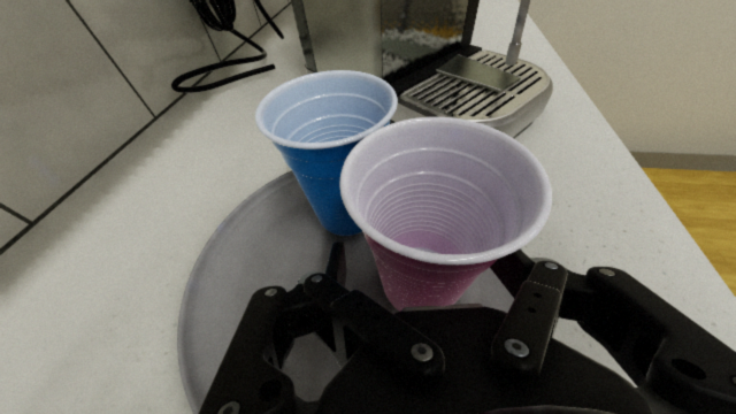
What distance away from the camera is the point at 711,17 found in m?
0.959

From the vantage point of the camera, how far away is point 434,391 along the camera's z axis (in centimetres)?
6.9

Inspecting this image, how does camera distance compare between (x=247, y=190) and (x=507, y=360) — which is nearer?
(x=507, y=360)

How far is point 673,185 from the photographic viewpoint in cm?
135.4

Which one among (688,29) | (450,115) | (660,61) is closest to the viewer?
(450,115)

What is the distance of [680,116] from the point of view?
4.029 ft

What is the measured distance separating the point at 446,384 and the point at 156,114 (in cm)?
52.4

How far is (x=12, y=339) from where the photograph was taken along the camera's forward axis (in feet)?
0.686

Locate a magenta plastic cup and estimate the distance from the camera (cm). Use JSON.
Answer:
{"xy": [416, 184], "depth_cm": 17.7}

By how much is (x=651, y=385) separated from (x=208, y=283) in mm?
252

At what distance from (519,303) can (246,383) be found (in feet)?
0.282

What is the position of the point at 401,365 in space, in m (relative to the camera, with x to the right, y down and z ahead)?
(0.009, 0.042, 0.072)

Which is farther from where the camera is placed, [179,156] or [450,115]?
[179,156]

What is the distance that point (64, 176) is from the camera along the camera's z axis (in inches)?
12.20

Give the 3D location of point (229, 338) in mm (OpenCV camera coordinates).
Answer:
(-99, 94, 192)

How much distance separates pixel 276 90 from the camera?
189 millimetres

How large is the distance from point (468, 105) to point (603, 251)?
18.5 cm

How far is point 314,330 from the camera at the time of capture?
0.116 meters
